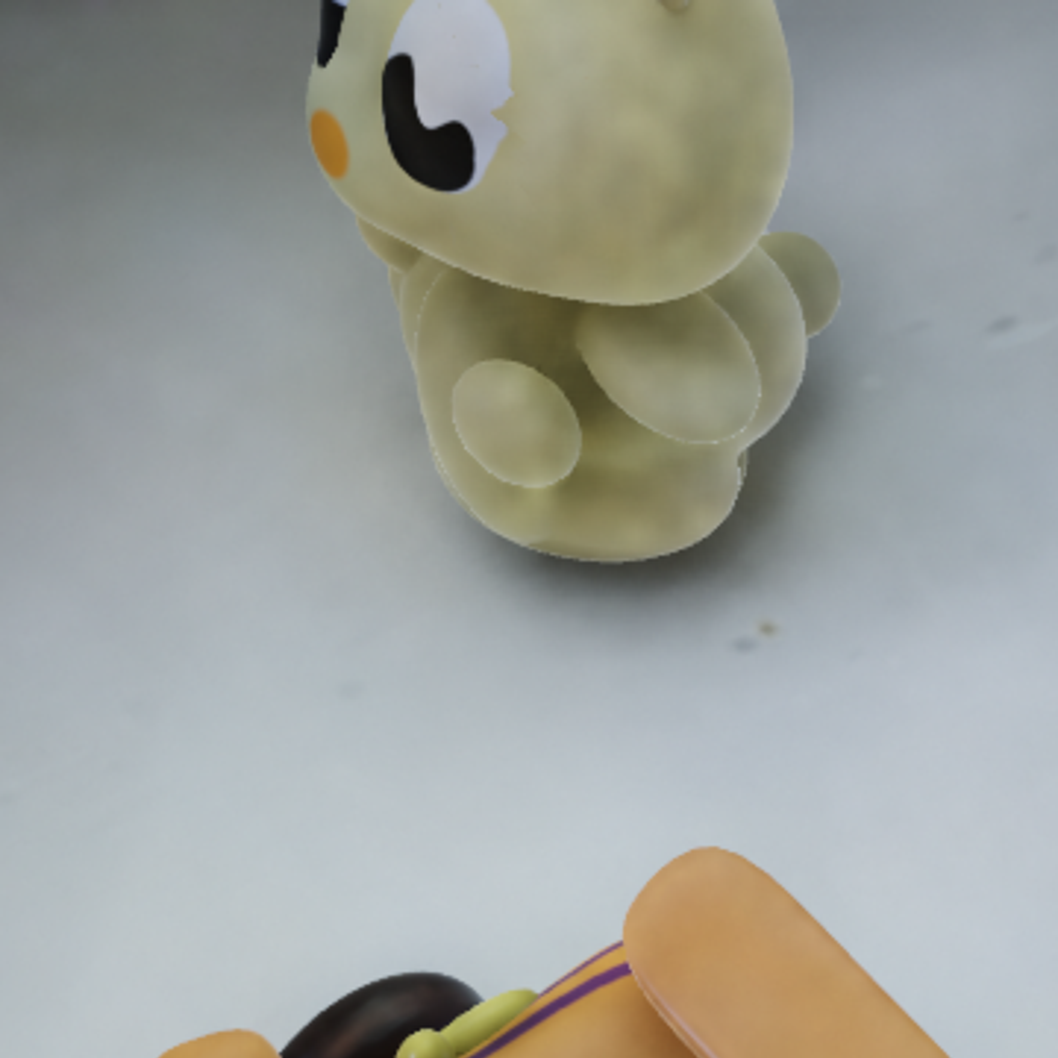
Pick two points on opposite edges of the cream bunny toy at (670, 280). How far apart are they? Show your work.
Real size ~ 5.6 cm
Opposite edges: (387, 280), (839, 280)
Size in pixels = 839 - 387 = 452 px
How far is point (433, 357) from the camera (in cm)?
51.9
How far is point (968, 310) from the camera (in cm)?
57.7
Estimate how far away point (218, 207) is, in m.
0.583
